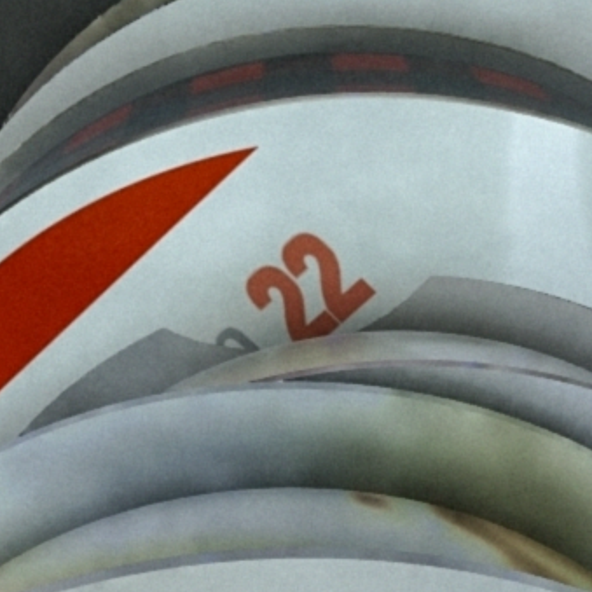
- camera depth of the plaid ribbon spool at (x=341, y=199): 116 mm
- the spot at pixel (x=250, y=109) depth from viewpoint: 113 mm
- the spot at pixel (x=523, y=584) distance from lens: 76 mm
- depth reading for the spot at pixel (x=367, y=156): 114 mm
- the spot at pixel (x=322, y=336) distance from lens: 120 mm
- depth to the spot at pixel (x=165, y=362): 121 mm
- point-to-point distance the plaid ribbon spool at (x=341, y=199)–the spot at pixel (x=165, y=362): 20 mm
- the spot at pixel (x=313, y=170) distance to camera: 115 mm
